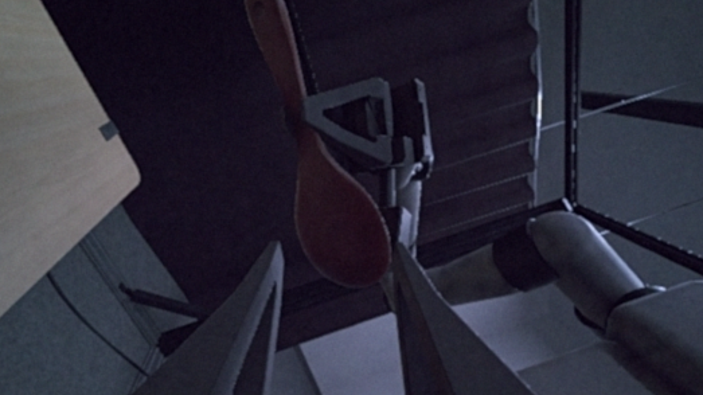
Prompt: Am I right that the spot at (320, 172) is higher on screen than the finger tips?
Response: Yes.

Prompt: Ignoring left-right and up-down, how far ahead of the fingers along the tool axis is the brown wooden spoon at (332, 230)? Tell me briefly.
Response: Something like 6.7cm.

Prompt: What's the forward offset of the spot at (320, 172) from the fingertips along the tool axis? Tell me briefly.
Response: 9.0cm along the approach axis.

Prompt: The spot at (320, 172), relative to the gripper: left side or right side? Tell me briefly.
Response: left

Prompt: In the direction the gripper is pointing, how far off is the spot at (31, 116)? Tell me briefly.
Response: About 23.0cm, forward only.

